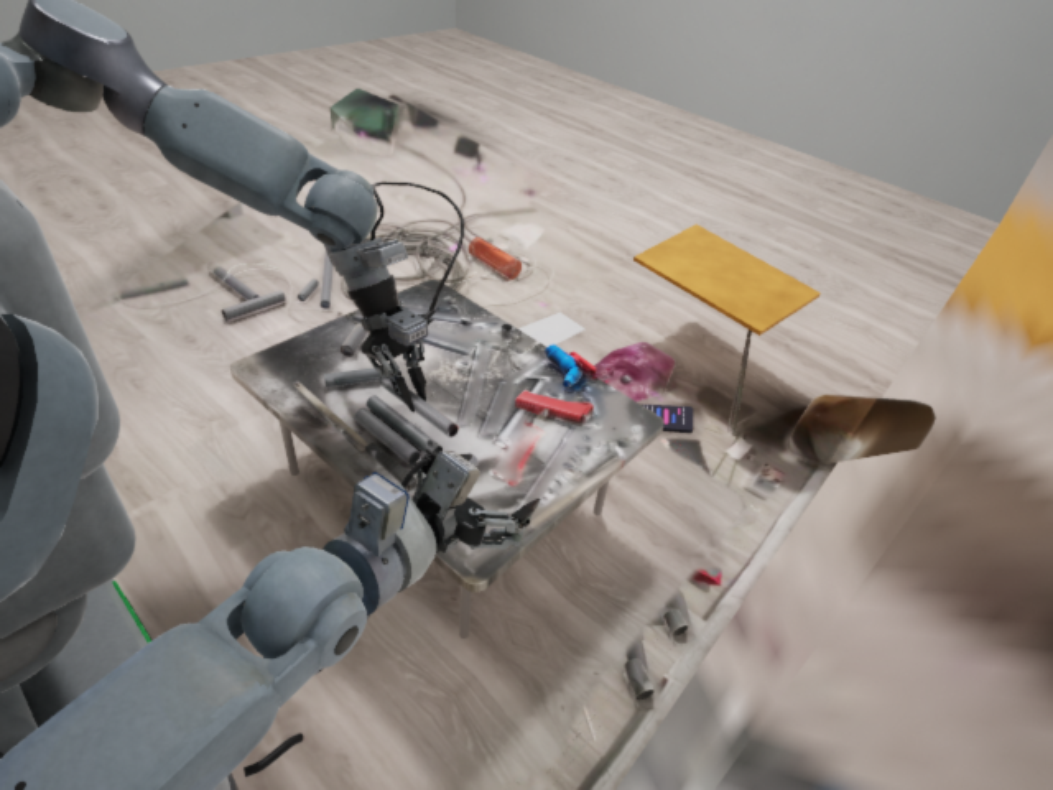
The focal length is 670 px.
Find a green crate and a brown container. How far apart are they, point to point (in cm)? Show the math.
Green crate: at (366, 114), depth ≈ 249.7 cm
Brown container: at (828, 436), depth ≈ 135.4 cm
Gap across the image ≈ 165.2 cm
Depth gap = 249.7 - 135.4 = 114.3 cm
Straight-line distance = √(gap across the image² + depth gap²) = √(165.2² + 114.3²) = 200.9 cm
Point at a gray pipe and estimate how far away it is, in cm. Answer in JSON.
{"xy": [375, 425], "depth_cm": 99.4}
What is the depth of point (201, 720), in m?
0.449
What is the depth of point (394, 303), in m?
0.947
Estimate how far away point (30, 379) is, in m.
0.323
